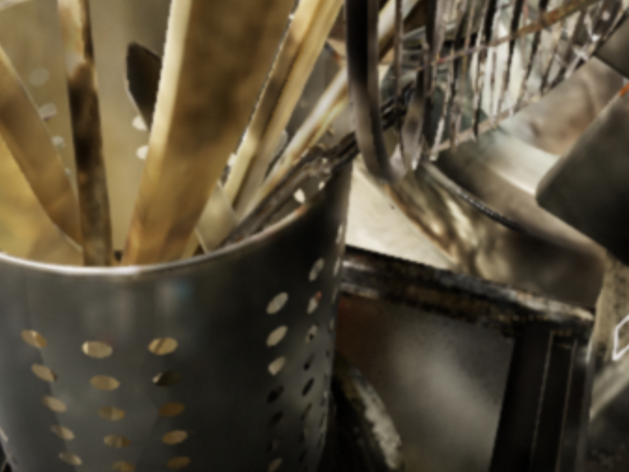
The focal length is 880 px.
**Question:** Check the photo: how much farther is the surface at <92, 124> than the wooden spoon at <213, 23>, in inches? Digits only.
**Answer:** 4.0

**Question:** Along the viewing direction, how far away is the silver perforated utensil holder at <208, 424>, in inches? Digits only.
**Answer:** 10.4

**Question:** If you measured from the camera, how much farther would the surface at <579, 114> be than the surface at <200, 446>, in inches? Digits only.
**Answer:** 6.4

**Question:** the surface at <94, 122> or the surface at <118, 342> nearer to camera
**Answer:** surface at <118, 342>

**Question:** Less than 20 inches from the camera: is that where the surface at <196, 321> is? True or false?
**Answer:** true

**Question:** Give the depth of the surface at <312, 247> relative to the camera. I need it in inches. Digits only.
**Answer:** 9.3

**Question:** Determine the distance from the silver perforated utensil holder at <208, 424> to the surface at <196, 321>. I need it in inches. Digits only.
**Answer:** 2.0

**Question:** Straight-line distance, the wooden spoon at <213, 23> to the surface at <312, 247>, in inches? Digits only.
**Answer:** 3.4

